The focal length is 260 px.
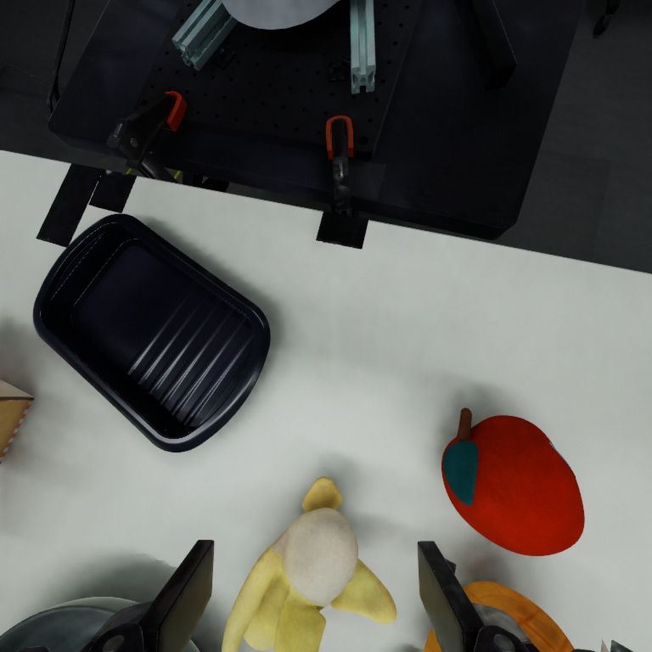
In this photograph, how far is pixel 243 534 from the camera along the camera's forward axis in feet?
0.78

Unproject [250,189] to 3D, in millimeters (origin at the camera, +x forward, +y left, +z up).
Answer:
(1183, 348, 623)

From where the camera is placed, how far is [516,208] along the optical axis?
25.7 cm

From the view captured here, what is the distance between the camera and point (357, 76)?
0.885ft

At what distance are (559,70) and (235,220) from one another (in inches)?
15.08

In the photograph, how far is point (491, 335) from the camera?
0.24 meters

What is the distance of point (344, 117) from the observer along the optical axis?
270mm

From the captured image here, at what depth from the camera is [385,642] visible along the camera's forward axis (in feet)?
0.69

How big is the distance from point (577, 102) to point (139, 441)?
70.82 inches

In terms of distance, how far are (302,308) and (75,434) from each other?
0.27 m

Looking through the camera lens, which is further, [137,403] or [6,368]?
[6,368]

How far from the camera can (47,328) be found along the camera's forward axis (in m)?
0.26

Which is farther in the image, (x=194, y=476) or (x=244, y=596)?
(x=194, y=476)

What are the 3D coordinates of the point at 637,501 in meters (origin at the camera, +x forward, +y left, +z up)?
(0.206, -0.248, -0.140)

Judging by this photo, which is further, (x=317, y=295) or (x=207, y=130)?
(x=207, y=130)

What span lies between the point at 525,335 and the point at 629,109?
62.07 inches

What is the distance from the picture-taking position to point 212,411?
0.23 m

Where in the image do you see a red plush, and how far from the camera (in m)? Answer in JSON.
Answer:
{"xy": [526, 490], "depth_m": 0.146}

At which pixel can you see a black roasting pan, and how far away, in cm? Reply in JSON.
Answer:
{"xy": [182, 314], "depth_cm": 27.6}
